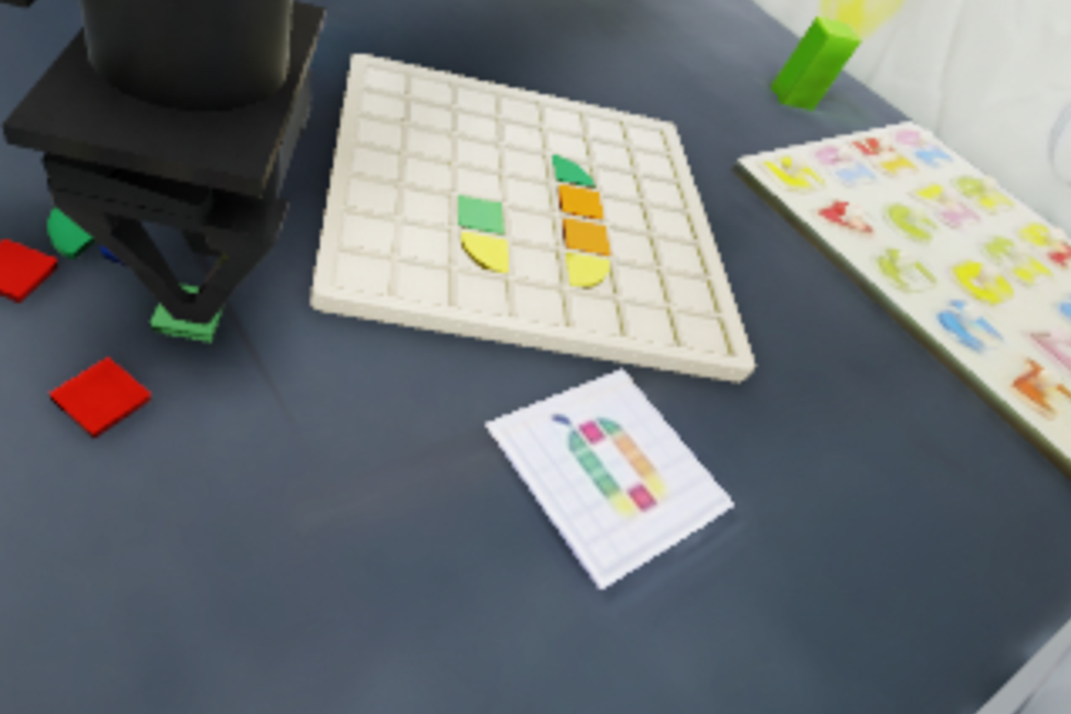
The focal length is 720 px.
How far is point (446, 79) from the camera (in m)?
0.459
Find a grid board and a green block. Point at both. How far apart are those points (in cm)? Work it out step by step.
Grid board: at (392, 106), depth ≈ 43.1 cm
Green block: at (806, 72), depth ≈ 55.2 cm
Difference across the image ≈ 31.4 cm
Depth difference = 55.2 − 43.1 = 12.1 cm
Straight-line distance = √(difference across the image² + depth difference²) = √(31.4² + 12.1²) = 33.7 cm
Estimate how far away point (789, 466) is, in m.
0.332
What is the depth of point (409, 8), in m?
0.532
